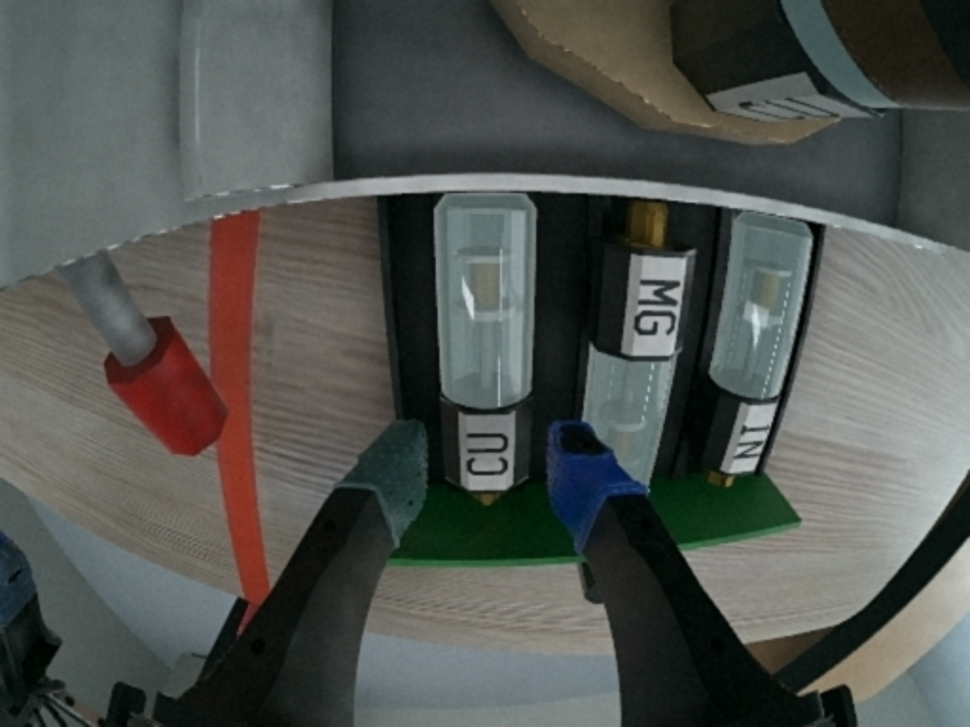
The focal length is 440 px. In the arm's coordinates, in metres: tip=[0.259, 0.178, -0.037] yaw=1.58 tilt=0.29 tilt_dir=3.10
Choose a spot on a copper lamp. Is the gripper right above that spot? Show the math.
Copper lamp: pixel (489, 224)
Spot straight below the gripper: (486, 421)
Gap right in the image ≈ 0.001 m
Gap up in the image ≈ 0.055 m
Image right, in the arm's axes = (cos(yaw), sin(yaw)) = (cos(1.58), sin(1.58)) = (-0.009, 1.000)
Image up, in the arm's axes = (-sin(yaw), cos(yaw)) = (-1.000, -0.009)
Move = gap right × image right + gap up × image up = 0.001 × (-0.009, 1.000) + 0.055 × (-1.000, -0.009) = (-0.055, 0.001) m
Goal = tip + move = (0.259, 0.178) + (-0.055, 0.001) = (0.204, 0.179) m
Length of the move = √((-0.055)² + 0.001²) = 0.055 m
Lined up (within 0.02 m)? 0.055 ≥ 0.02, so no
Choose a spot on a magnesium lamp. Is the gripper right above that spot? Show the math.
Magnesium lamp: pixel (652, 328)
Spot straight below the gripper: (486, 421)
Gap right in the image ≈ 0.045 m
Gap up in the image ≈ 0.028 m
Image right, in the arm's axes = (cos(yaw), sin(yaw)) = (cos(1.58), sin(1.58)) = (-0.009, 1.000)
Image up, in the arm's axes = (-sin(yaw), cos(yaw)) = (-1.000, -0.009)
Move = gap right × image right + gap up × image up = 0.045 × (-0.009, 1.000) + 0.028 × (-1.000, -0.009) = (-0.028, 0.045) m
Goal = tip + move = (0.259, 0.178) + (-0.028, 0.045) = (0.231, 0.223) m
Length of the move = √((-0.028)² + 0.045²) = 0.053 m
Lined up (within 0.02 m)? 0.053 ≥ 0.02, so no
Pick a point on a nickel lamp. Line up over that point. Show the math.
Nickel lamp: pixel (779, 260)
Spot straight below the gripper: (486, 421)
Gap right in the image ≈ 0.086 m
Gap up in the image ≈ 0.050 m
Image right, in the arm's axes = (cos(yaw), sin(yaw)) = (cos(1.58), sin(1.58)) = (-0.009, 1.000)
Image up, in the arm's axes = (-sin(yaw), cos(yaw)) = (-1.000, -0.009)
Move = gap right × image right + gap up × image up = 0.086 × (-0.009, 1.000) + 0.050 × (-1.000, -0.009) = (-0.051, 0.086) m
Goal = tip + move = (0.259, 0.178) + (-0.051, 0.086) = (0.208, 0.264) m
Length of the move = √((-0.051)² + 0.086²) = 0.100 m
Lined up before the move (within 0.02 m)? 0.100 ≥ 0.02, so no
